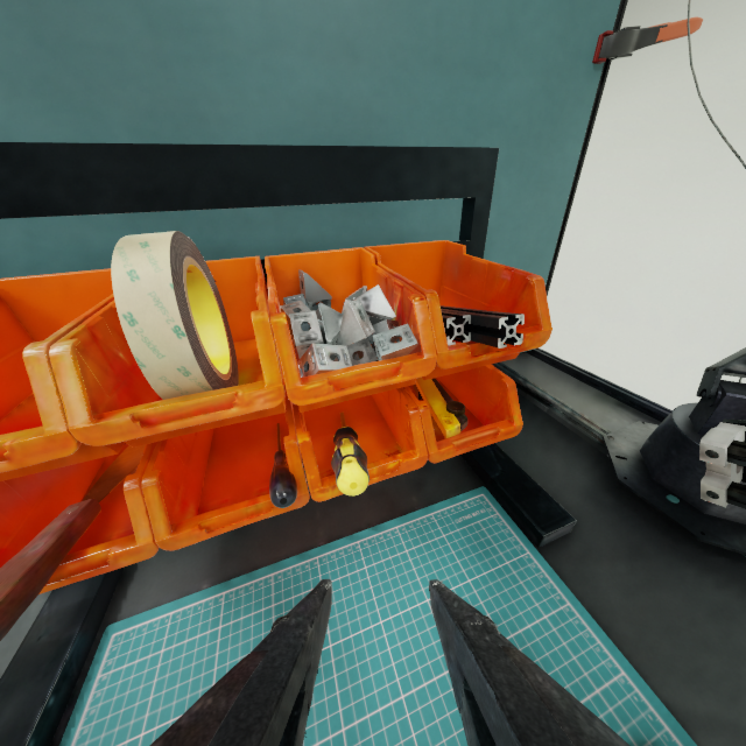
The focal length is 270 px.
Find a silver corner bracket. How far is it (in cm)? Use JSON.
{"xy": [353, 314], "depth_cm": 19.1}
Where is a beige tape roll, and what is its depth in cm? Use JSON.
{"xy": [149, 298], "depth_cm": 13.5}
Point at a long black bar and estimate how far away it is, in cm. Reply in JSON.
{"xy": [90, 191], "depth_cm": 21.3}
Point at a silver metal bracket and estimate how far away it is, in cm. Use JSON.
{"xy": [310, 357], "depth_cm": 18.1}
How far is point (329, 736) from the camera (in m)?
0.207
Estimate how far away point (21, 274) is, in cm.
34.4
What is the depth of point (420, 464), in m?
0.242
